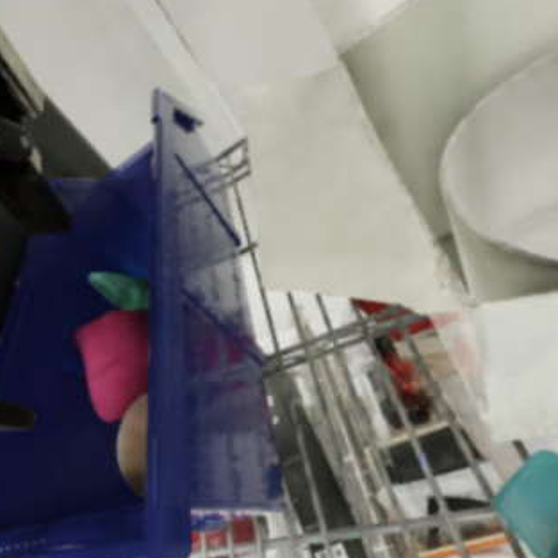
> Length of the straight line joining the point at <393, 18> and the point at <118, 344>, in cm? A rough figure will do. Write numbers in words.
Twenty centimetres
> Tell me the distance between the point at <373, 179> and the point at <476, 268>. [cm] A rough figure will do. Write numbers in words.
Seven centimetres
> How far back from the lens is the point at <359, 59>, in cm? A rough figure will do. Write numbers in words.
Sixteen centimetres
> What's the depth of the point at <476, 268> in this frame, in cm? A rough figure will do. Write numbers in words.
Sixteen centimetres
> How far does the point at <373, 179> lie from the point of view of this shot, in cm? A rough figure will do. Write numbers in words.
Eleven centimetres
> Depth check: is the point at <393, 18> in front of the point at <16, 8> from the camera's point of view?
Yes
